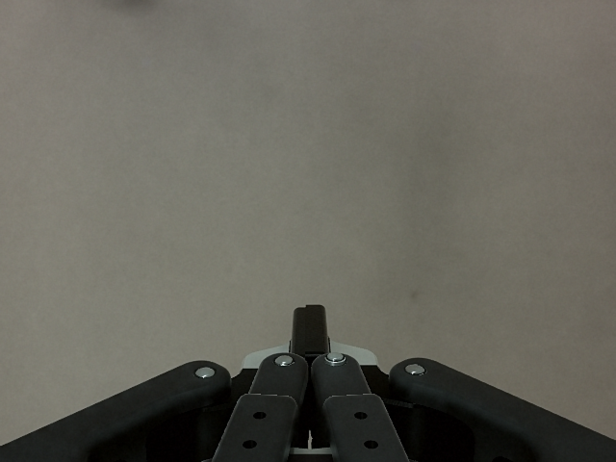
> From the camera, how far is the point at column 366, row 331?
About 12.3 inches.
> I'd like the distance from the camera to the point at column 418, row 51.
About 13.2 inches.
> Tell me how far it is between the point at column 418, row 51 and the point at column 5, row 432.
About 12.6 inches.
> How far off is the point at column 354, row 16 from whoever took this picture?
About 13.4 inches.
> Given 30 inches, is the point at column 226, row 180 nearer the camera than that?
Yes.
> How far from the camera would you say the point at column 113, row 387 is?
About 12.1 inches.
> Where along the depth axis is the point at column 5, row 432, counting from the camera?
About 12.0 inches.
